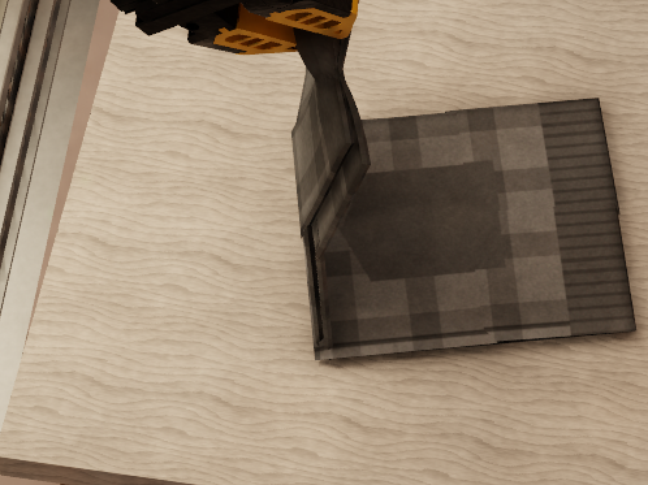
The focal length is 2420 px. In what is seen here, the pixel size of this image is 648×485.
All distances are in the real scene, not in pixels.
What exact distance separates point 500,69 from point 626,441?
230mm

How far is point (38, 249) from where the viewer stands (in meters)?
1.37

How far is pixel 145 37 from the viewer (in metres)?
1.30

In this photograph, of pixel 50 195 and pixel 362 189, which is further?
pixel 50 195

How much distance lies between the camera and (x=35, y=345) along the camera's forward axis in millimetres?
1200

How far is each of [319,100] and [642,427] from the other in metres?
0.23

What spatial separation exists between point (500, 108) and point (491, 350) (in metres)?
0.14

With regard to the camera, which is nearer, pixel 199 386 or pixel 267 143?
pixel 199 386

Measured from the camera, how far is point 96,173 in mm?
1256

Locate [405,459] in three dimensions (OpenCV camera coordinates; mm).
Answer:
(39, 104, 1158)

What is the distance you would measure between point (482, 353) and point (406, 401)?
0.150ft

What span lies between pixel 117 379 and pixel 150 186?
115 mm

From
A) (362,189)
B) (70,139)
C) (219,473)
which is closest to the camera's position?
(219,473)

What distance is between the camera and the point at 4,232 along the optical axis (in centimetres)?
139.0

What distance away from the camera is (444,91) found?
127.7 cm

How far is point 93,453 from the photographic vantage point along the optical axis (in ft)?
3.83

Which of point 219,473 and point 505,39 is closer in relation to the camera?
point 219,473

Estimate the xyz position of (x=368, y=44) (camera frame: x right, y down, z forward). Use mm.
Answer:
(24, -106, 1295)

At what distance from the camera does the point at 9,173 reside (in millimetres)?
1404

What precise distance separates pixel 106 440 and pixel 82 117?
287 mm

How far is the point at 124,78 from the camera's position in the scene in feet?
4.23

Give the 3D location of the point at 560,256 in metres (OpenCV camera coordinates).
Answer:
(0.118, 0.007, 1.207)

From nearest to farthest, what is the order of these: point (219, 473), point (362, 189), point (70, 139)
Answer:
1. point (219, 473)
2. point (362, 189)
3. point (70, 139)
